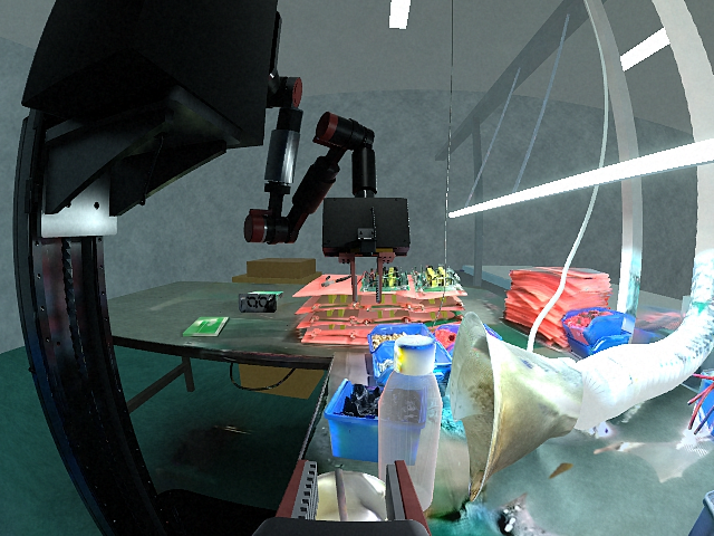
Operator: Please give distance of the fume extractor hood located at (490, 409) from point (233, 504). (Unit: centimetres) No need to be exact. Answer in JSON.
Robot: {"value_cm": 72}
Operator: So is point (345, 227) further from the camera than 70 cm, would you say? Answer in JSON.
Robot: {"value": false}
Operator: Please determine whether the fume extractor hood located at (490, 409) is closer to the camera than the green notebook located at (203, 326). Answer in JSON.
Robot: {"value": true}
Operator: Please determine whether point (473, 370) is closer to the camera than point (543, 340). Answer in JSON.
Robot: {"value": true}
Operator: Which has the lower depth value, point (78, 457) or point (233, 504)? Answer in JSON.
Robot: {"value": "point (78, 457)"}
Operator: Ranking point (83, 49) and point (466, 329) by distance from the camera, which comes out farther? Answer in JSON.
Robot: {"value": "point (466, 329)"}
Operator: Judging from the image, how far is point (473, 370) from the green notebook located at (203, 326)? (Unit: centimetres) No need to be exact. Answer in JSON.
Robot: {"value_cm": 77}
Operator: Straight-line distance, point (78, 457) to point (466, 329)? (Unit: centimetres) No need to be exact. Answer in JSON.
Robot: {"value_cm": 57}
